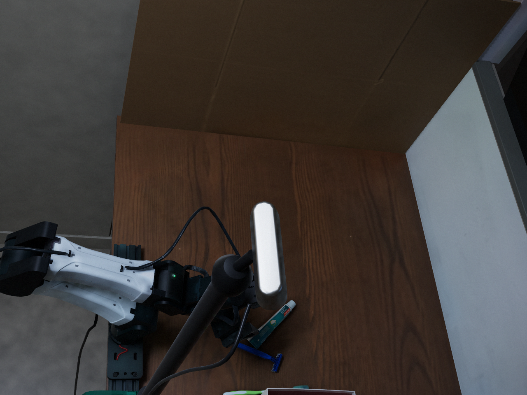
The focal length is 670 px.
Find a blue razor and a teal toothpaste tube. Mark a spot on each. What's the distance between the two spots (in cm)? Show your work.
Blue razor: pixel (243, 347), depth: about 143.8 cm
Teal toothpaste tube: pixel (281, 313), depth: about 150.1 cm
Gap across the image: about 10.5 cm
Depth gap = 150.1 - 143.8 = 6.3 cm
Straight-line distance = sqrt(gap across the image^2 + depth gap^2) = sqrt(10.5^2 + 6.3^2) = 12.2 cm
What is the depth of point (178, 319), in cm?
144.6
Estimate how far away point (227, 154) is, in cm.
171.3
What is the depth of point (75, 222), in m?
2.127
